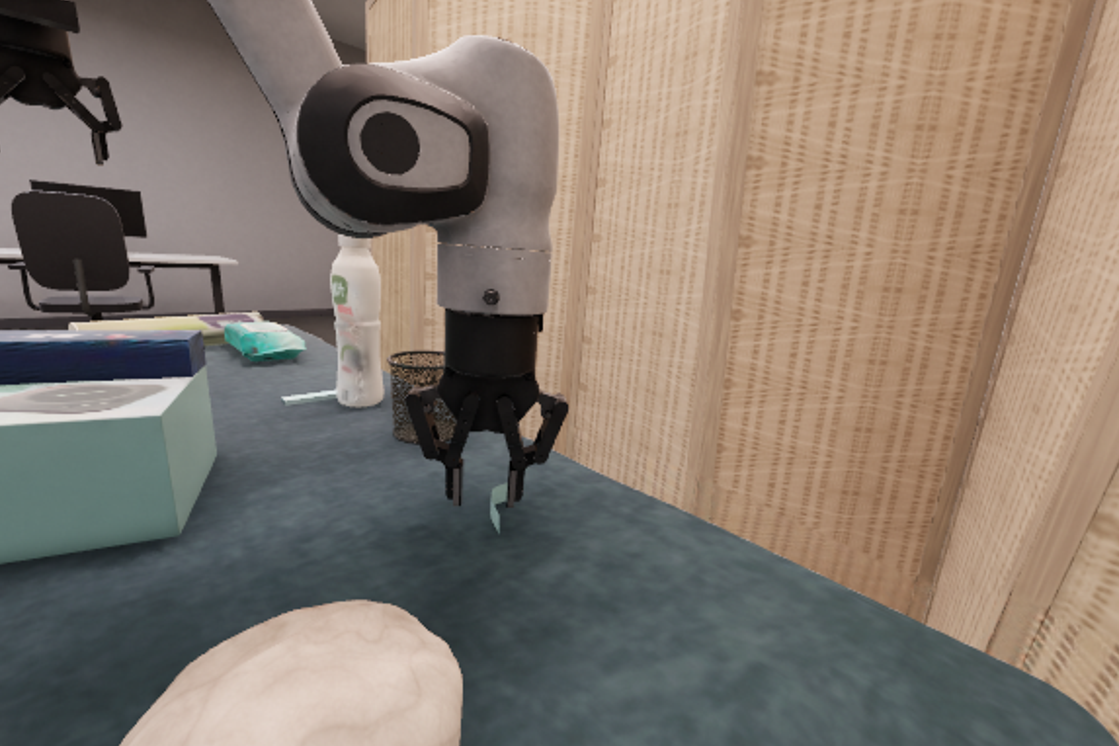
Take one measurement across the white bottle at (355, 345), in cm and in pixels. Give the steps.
Actual size ≈ 22.0 cm
Endpoints: (354, 246), (357, 405)
Apparent size = √((357 - 354)² + (405 - 246)²) = 159 px
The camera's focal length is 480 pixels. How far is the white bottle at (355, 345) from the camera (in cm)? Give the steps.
Depth = focal length · actual size / apparent size = 480 · 22.0 / 159 = 66.4 cm
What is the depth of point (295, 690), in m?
0.173
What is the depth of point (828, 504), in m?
0.995
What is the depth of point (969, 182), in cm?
83.4
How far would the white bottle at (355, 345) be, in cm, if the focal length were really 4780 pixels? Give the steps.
Depth = focal length · actual size / apparent size = 4780 · 22.0 / 159 = 661.4 cm
